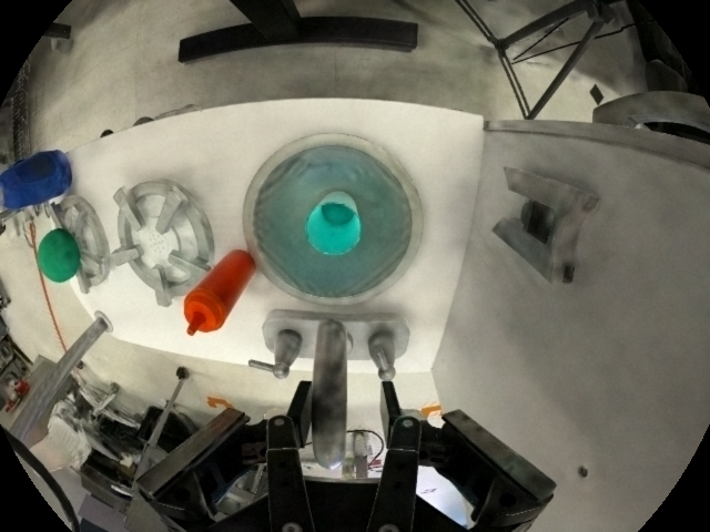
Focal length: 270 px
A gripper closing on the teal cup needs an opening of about 5.6 cm.
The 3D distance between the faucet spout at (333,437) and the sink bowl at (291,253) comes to 20.0 cm.
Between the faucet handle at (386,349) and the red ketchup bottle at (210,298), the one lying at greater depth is the faucet handle.
